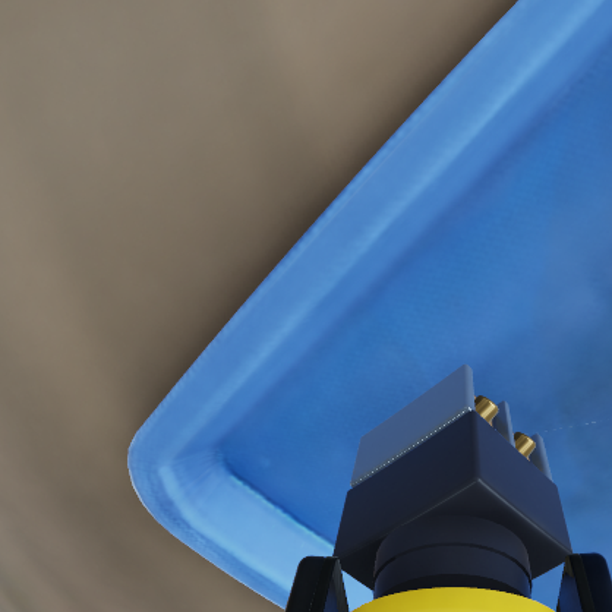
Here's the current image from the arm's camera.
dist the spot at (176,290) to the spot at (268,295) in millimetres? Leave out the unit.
51
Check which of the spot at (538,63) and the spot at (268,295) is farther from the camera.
spot at (268,295)
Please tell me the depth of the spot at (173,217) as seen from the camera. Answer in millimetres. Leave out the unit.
181
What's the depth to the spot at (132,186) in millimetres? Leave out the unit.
181
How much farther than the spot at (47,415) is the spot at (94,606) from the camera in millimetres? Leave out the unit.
63
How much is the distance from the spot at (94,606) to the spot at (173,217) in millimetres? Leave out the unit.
251
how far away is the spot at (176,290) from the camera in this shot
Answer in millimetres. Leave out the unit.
191
